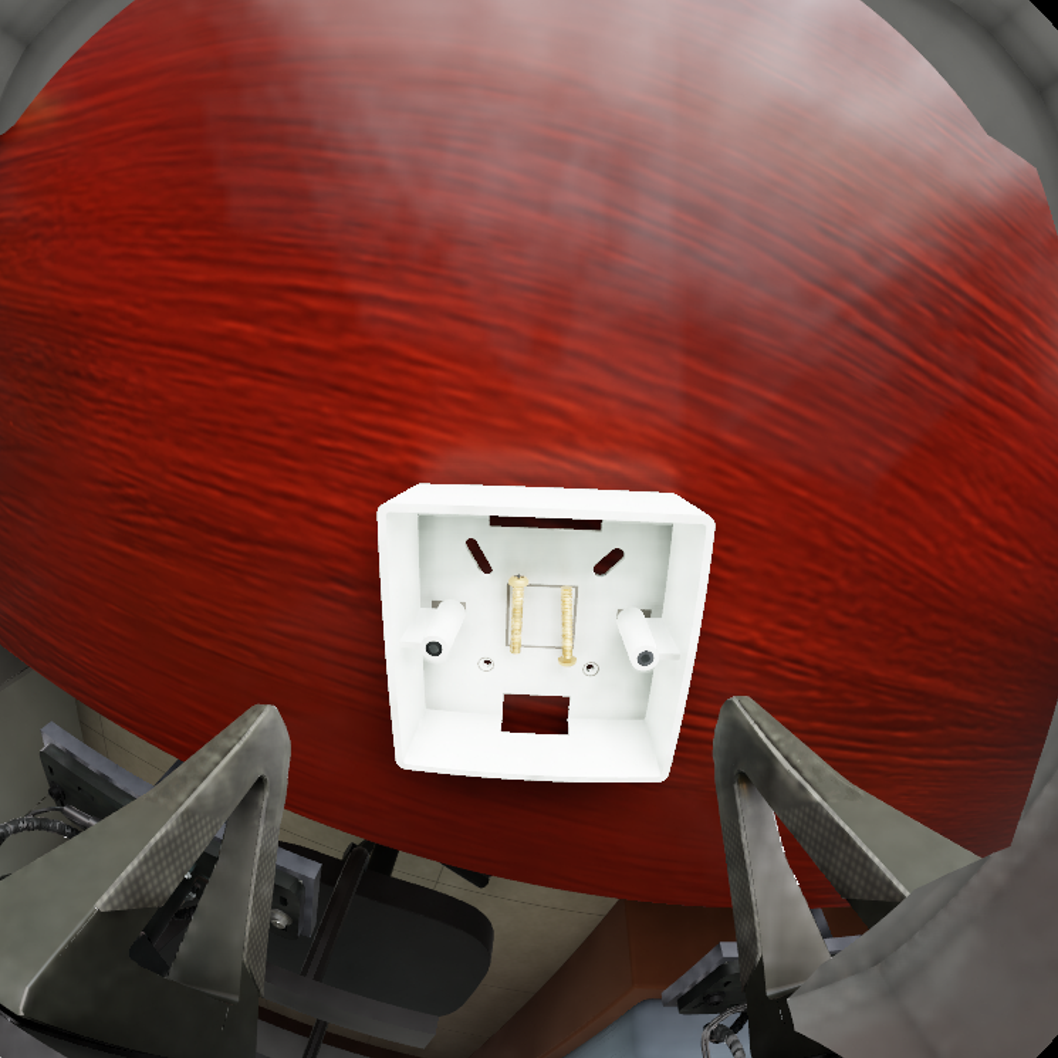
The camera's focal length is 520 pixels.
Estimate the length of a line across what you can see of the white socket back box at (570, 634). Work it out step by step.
True span ≈ 8.9 cm
Opposite edges: (383, 627), (698, 640)
Apparent span = √((698 - 383)² + (640 - 627)²) = 315 px
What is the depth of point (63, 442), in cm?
17.7
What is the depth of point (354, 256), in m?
0.148
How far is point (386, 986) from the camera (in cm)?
68.8
